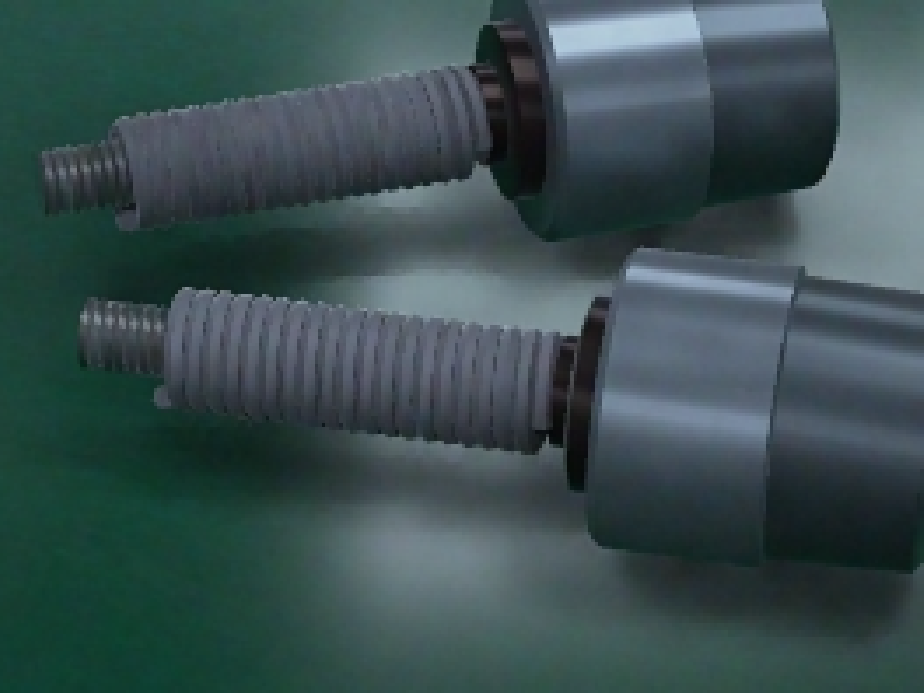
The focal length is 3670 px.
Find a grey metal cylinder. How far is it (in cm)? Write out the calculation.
Pixel: (754, 411)
Edges: (727, 563), (760, 263)
Span in the image = sqrt((760 - 727)^2 + (563 - 263)^2) = 302 px
Actual span: about 3.1 cm
Distance = focal length * actual span / span in the image = 3670 * 3.1 / 302 = 37.7 cm
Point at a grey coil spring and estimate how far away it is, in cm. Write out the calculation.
Pixel: (435, 383)
Edges: (165, 347), (552, 394)
Span in the image = sqrt((552 - 165)^2 + (394 - 347)^2) = 390 px
Actual span: about 4.2 cm
Distance = focal length * actual span / span in the image = 3670 * 4.2 / 390 = 39.5 cm
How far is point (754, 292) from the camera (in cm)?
37.5
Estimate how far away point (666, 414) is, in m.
0.373
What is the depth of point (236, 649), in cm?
38.7
